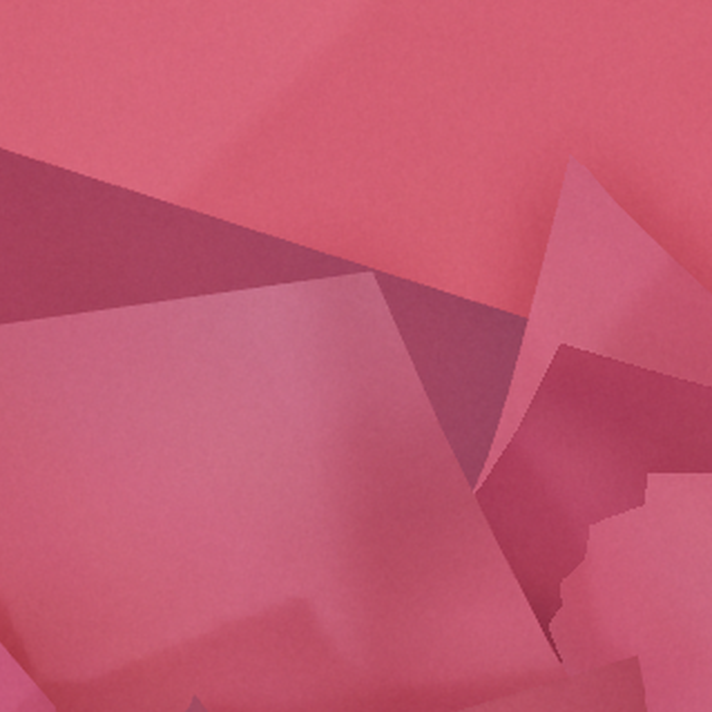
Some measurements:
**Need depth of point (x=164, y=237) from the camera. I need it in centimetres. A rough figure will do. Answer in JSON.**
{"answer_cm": 8}

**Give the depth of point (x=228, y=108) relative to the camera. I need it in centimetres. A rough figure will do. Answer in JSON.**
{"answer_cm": 2}

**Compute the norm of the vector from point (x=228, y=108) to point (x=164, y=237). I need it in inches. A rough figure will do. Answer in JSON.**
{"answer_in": 2}

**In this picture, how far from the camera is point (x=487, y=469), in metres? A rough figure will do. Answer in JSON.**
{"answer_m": 0.03}

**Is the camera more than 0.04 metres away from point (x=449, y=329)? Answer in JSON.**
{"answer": true}

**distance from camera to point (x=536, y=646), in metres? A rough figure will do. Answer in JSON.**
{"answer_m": 0.03}

